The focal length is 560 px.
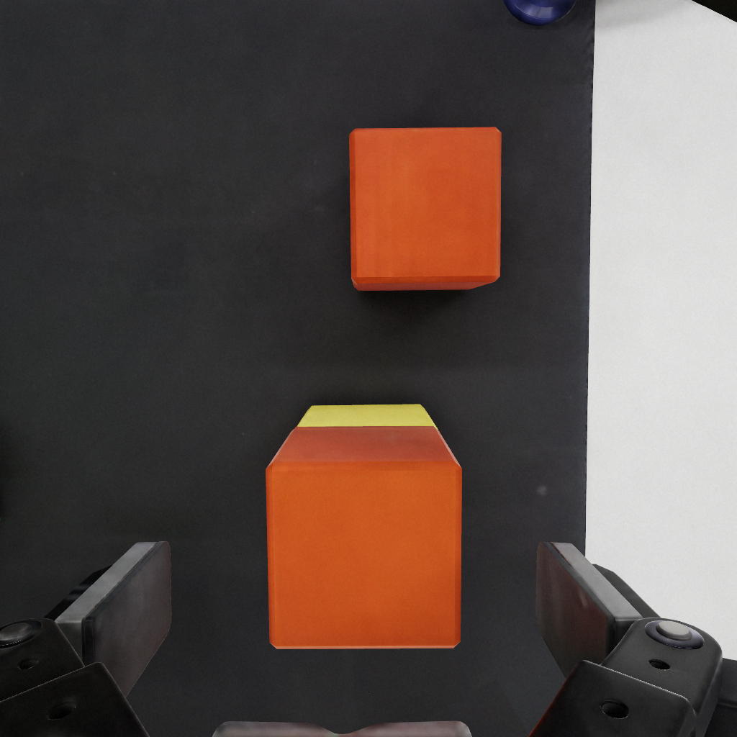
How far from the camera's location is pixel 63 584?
0.810ft

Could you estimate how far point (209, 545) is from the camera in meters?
0.245

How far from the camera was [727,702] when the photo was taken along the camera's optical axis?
78 millimetres

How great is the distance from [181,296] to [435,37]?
0.490 ft

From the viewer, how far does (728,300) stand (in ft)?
0.783

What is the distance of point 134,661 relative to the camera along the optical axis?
109mm

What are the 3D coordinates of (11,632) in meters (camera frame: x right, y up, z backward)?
(-0.053, -0.039, -0.083)

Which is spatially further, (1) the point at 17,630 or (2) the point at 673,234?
(2) the point at 673,234

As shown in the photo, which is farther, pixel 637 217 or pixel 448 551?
pixel 637 217

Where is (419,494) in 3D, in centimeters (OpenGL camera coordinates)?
(1.3, -3.2, -14.0)

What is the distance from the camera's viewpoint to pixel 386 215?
183mm

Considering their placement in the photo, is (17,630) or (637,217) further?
(637,217)

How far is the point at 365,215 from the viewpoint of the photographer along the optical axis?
0.183m

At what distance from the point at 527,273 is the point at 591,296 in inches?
1.18

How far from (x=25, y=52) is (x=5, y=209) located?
2.52 inches

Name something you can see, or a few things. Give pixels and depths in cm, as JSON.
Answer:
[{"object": "red cube", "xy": [359, 505], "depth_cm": 14.0}]

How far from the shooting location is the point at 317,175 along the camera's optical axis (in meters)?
0.232

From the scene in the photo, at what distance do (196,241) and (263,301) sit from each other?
0.123ft
